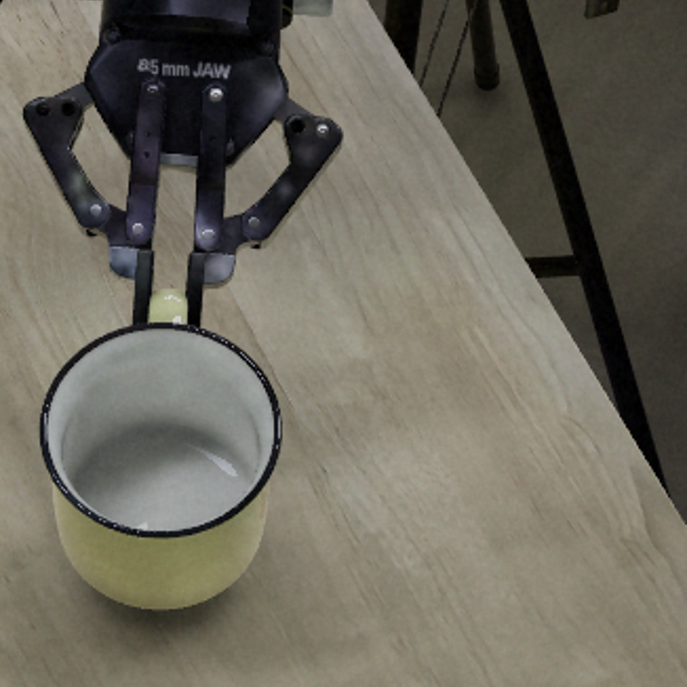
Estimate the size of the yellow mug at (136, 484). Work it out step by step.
Physical size ≈ 11.2 cm
Edge pixels: (67, 554), (258, 364)
Size in the image = √((258 − 67)² + (554 − 364)²) = 269 px
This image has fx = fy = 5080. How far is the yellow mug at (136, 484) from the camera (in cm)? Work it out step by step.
Depth = focal length × physical size ÷ size in the image = 5080 × 11.2 ÷ 269 = 211.5 cm
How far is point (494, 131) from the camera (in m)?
3.523
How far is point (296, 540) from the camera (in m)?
2.126
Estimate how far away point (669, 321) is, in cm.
337.1
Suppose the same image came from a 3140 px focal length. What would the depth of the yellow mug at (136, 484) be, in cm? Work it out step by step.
Depth = focal length × physical size ÷ size in the image = 3140 × 11.2 ÷ 269 = 130.7 cm
